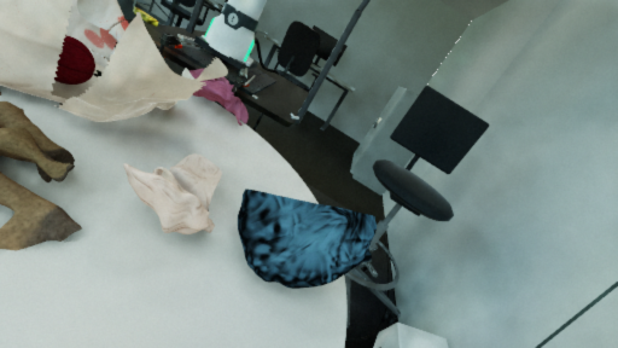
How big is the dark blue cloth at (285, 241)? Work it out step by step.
Actual size ≈ 17.2 cm
Edge pixels: (239, 232), (371, 259)
Apparent size = √((371 - 239)² + (259 - 232)²) = 135 px
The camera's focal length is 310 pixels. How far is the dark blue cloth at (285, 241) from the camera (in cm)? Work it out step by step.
Distance = focal length × actual size / apparent size = 310 × 17.2 / 135 = 39.5 cm
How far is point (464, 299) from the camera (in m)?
1.339
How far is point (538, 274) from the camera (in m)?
1.068
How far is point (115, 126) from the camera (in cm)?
50.1
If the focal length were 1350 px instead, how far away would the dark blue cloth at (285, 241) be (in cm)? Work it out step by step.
Distance = focal length × actual size / apparent size = 1350 × 17.2 / 135 = 172.0 cm
